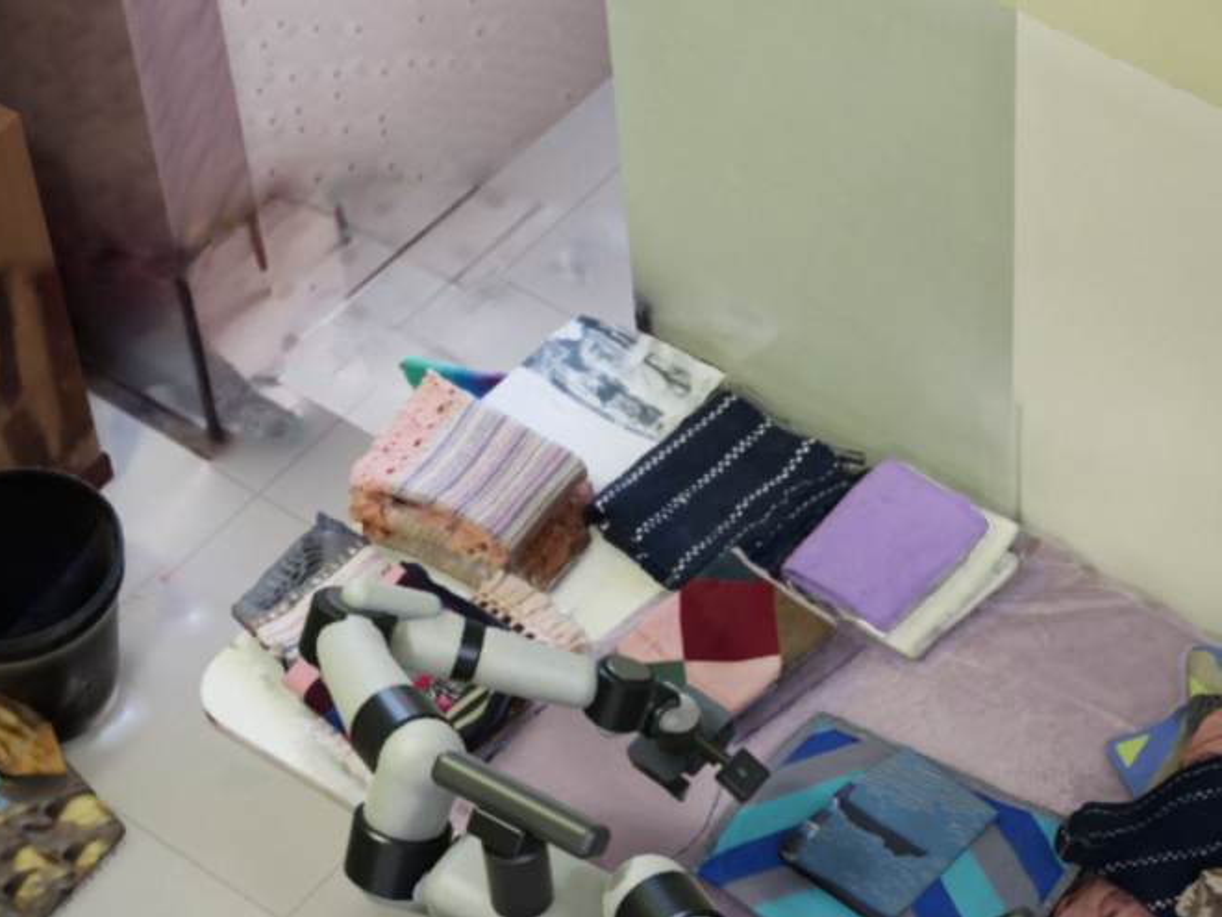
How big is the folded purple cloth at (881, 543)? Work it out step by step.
Physical size: about 15.5 cm
Endpoints: (838, 503), (934, 591)
Size in pixels = sqrt((934 - 838)^2 + (591 - 503)^2) = 130 px
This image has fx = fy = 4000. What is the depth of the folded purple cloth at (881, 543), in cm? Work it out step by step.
Depth = focal length * physical size / size in pixels = 4000 * 15.5 / 130 = 476.9 cm
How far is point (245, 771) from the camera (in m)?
5.39
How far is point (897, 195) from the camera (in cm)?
437.8
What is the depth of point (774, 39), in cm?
433.3
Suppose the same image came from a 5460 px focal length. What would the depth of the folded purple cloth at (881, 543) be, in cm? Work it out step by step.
Depth = focal length * physical size / size in pixels = 5460 * 15.5 / 130 = 651.0 cm
